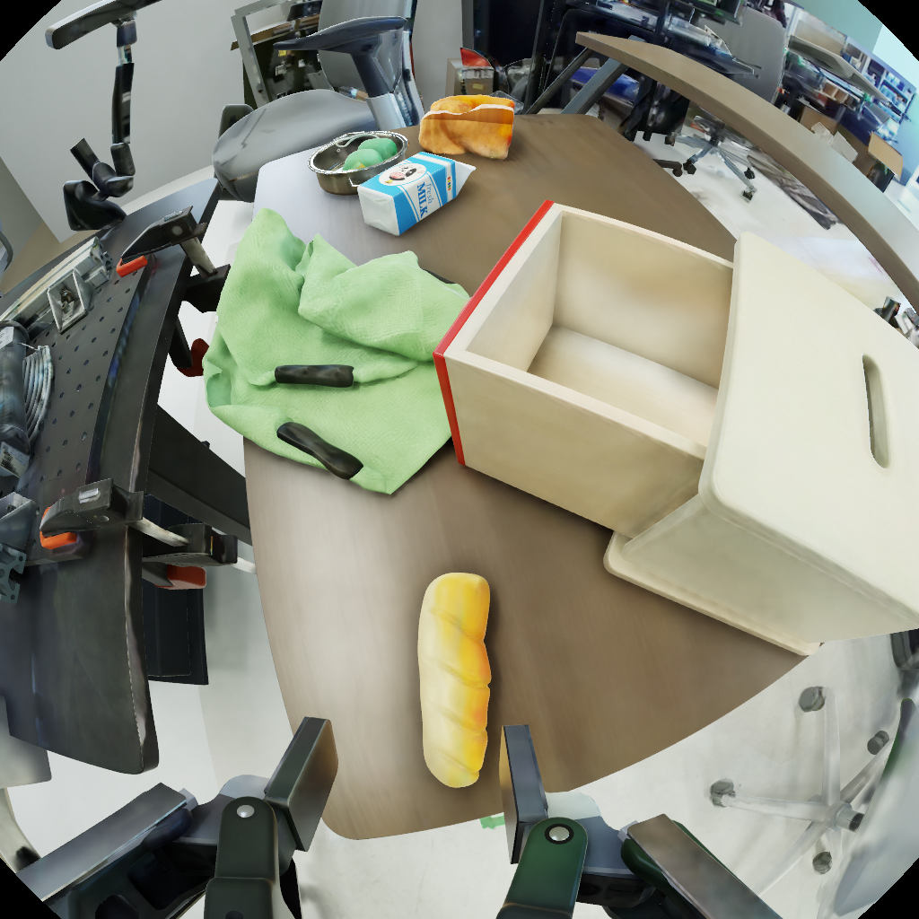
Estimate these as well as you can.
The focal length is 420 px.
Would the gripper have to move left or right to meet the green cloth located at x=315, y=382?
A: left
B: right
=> A
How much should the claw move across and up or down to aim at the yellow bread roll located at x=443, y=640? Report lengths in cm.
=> 0.6 centimeters right / 0.9 centimeters up
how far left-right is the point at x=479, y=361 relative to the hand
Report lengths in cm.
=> 1.9 centimeters right
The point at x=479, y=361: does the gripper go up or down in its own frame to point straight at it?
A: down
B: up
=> B
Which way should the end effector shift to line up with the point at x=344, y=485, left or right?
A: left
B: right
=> A
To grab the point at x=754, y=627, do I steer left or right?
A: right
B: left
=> A
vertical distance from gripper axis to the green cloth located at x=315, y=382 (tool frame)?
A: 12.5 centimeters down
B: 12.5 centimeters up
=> B
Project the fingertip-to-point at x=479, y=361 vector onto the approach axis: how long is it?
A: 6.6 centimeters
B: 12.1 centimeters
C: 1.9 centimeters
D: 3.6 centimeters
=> D
